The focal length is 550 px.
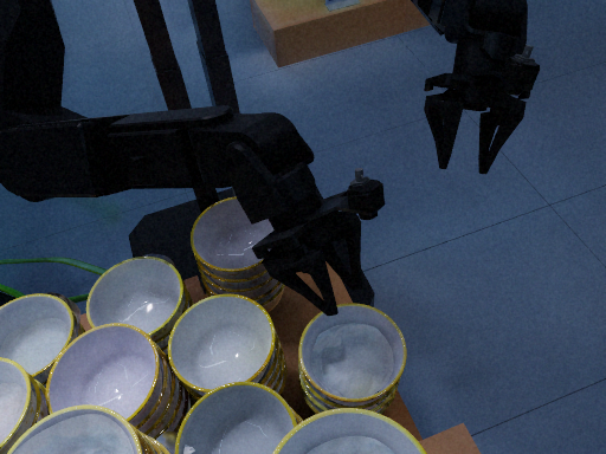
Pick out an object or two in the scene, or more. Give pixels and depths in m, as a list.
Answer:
- bowl (216, 351): 0.662 m

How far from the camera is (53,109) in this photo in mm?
716

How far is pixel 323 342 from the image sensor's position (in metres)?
0.657

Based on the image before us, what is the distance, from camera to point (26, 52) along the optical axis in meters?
0.662

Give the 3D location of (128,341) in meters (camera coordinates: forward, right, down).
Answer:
(0.613, -0.195, 0.127)

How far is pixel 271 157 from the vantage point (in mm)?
519

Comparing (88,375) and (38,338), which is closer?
(88,375)

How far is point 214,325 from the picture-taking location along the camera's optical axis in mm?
668

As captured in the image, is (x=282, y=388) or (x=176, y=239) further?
(x=176, y=239)

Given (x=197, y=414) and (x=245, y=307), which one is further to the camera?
(x=245, y=307)

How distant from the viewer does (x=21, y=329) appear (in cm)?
70.3

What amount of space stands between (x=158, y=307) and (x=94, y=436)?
0.889 ft

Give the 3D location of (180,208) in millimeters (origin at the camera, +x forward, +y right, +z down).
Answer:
(1747, -389, -58)

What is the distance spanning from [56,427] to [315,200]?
0.993ft

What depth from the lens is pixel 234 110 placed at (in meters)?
1.146

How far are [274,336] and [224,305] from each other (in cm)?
8.1

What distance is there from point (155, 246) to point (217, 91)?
2.313ft

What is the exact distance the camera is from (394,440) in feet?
1.288
